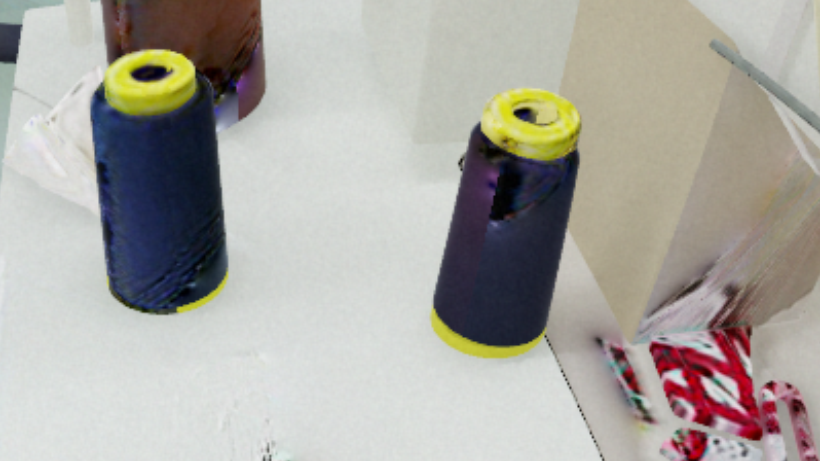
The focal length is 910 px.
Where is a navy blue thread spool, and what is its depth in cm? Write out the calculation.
Position in the image: (161, 229)
Endpoints: (96, 187), (219, 176)
Apparent size = sqrt((219 - 96)^2 + (187 - 176)^2) = 123 px
True size ≈ 4.9 cm
Distance from the camera = focal length * true size / apparent size = 910 * 4.9 / 123 = 36.3 cm
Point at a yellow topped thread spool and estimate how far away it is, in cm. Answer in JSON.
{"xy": [545, 130], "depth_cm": 30.4}
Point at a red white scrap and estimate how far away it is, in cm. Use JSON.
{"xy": [718, 363], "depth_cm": 36.9}
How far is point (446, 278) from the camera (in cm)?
36.2
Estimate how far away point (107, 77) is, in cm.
32.4
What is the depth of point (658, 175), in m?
0.34
